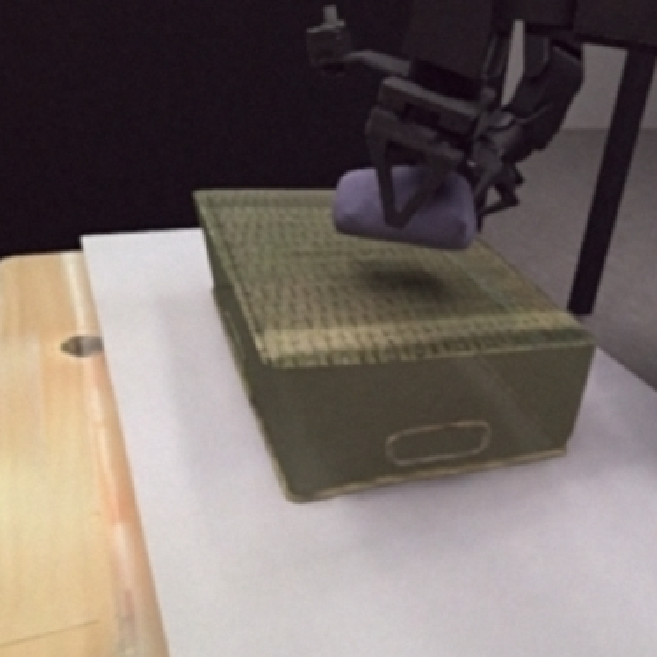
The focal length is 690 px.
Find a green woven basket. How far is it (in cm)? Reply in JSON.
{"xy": [418, 339], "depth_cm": 50.9}
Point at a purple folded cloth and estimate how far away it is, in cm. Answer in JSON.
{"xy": [357, 208], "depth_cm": 52.7}
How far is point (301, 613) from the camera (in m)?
0.435
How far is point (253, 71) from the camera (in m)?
1.572
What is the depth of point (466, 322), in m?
0.544
